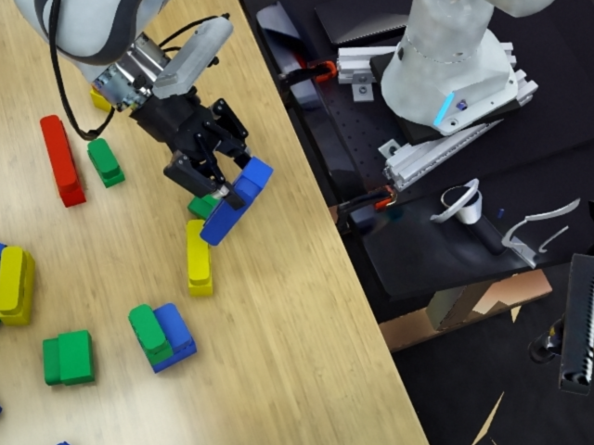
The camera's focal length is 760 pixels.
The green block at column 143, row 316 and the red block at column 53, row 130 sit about 34 cm from each other.
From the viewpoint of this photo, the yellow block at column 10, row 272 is 102 cm away.
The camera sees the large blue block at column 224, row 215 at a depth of 96 cm.
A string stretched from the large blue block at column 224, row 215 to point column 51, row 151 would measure 31 cm.
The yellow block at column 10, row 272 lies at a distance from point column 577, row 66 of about 100 cm.
